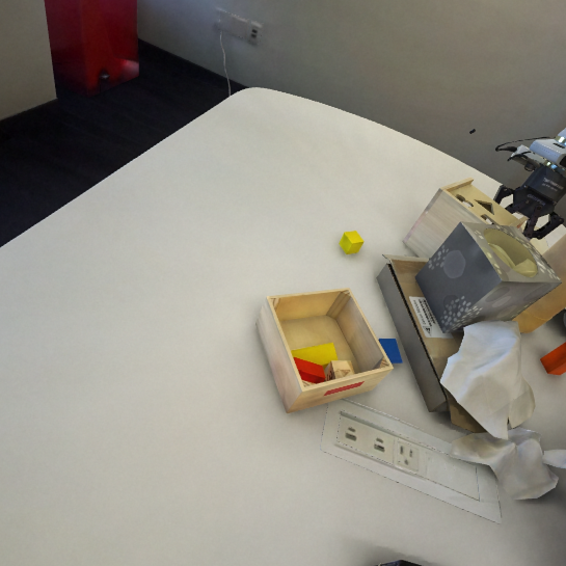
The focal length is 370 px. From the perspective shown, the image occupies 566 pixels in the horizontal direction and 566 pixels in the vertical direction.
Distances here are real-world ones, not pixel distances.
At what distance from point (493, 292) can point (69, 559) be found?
519 millimetres

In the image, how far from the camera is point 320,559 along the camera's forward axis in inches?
14.25

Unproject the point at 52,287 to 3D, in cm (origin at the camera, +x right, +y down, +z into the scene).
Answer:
(-28.4, 0.4, 46.8)

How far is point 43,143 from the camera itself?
177.5cm

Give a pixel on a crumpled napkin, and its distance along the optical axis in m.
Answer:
(515, 475), 0.473 m

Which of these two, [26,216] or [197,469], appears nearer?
[197,469]

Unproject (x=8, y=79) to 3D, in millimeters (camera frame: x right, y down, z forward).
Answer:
(-1170, -874, 1594)

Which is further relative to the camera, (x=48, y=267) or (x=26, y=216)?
(x=26, y=216)

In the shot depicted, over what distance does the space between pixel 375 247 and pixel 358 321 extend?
0.258 m

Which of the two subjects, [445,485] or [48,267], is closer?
[445,485]

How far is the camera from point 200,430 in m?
0.408

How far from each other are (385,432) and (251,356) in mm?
195

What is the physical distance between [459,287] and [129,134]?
2.045m

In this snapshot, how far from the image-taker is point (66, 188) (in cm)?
163.0

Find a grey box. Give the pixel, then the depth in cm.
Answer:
[466, 266], 50.1 cm

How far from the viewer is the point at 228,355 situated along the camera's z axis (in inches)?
18.71

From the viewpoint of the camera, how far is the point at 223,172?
2.414 ft

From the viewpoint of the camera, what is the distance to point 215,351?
1.554 ft

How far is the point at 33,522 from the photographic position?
324mm

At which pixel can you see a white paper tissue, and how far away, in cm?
(492,381), 46.7 cm

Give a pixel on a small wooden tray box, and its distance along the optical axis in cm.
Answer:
(298, 314), 53.2 cm
